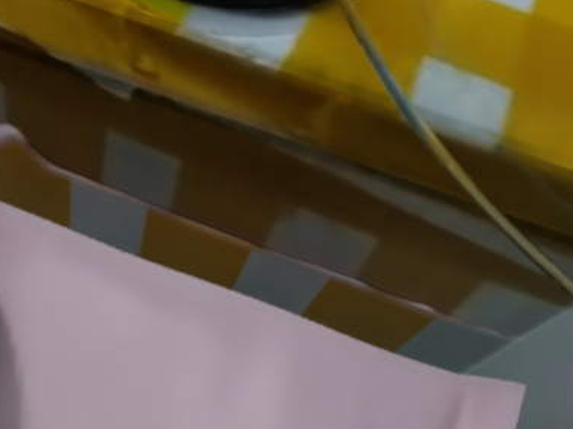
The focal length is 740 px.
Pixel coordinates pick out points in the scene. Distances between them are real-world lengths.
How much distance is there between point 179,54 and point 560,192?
0.15 meters

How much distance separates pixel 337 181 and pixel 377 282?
0.08 metres

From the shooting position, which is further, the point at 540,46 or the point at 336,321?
the point at 336,321

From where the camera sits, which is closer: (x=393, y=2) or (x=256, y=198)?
(x=393, y=2)

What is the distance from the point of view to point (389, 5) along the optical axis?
11.37 inches

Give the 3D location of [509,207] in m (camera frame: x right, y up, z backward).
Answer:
(0.084, 0.003, -0.288)

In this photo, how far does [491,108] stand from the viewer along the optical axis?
0.27 metres

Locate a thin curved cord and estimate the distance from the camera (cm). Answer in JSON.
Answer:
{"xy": [415, 119], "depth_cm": 18.2}

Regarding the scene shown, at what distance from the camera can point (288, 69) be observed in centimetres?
26.1

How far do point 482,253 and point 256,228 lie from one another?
10.0cm

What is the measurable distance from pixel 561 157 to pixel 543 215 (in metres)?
0.03

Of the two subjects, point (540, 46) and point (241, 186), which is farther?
point (241, 186)

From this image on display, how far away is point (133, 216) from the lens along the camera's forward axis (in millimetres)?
369

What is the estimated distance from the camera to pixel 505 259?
12.35 inches

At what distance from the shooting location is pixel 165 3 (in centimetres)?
26.3

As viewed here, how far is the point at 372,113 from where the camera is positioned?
26.4cm

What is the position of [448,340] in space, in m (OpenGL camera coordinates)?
(0.082, -0.064, -0.389)

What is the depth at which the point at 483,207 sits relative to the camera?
0.18 metres
